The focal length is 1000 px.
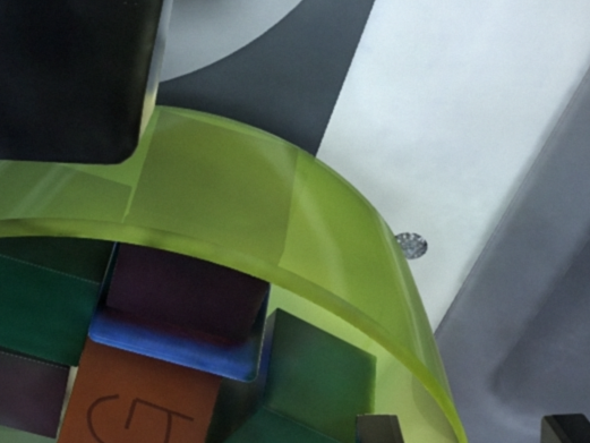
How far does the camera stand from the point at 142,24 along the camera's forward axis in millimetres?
97

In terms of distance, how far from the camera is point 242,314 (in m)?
0.17

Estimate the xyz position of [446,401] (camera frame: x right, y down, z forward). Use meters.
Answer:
(0.023, 0.027, 0.152)

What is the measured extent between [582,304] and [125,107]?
0.584ft

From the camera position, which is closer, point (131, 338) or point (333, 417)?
point (131, 338)

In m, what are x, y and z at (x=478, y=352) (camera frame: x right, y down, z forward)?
(0.039, 0.028, 0.213)

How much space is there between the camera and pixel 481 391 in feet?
0.73

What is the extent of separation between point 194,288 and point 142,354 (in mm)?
16

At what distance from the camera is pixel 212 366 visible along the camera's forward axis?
0.17 m

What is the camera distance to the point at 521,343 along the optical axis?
0.24 meters

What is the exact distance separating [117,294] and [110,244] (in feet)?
0.03

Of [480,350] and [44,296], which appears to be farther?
[480,350]

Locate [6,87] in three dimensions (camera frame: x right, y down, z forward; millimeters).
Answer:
(-31, -14, 105)

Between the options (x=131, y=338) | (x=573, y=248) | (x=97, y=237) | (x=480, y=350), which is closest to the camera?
(x=97, y=237)

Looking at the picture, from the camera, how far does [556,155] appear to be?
0.17 metres

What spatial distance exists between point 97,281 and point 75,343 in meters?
0.02

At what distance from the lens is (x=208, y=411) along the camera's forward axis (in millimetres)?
178

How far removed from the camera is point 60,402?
0.632 ft

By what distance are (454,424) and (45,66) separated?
0.283ft

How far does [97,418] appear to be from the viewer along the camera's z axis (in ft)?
0.58

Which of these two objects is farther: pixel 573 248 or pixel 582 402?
pixel 582 402

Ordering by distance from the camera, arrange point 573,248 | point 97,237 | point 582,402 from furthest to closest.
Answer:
point 582,402
point 573,248
point 97,237

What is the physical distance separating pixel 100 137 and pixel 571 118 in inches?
3.57
